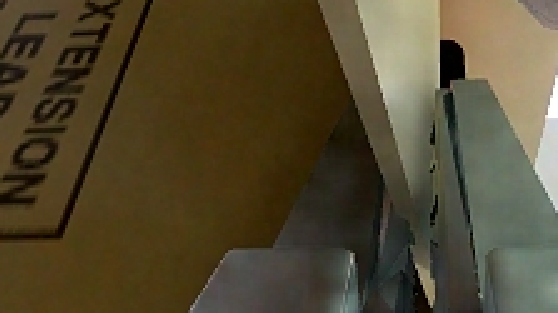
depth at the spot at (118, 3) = 4.6 inches
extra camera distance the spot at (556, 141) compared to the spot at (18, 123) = 15.0 inches
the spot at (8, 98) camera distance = 4.3 inches
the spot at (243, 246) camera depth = 3.2 inches
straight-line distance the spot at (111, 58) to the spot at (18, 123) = 0.7 inches
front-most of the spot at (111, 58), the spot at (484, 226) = the spot at (484, 226)
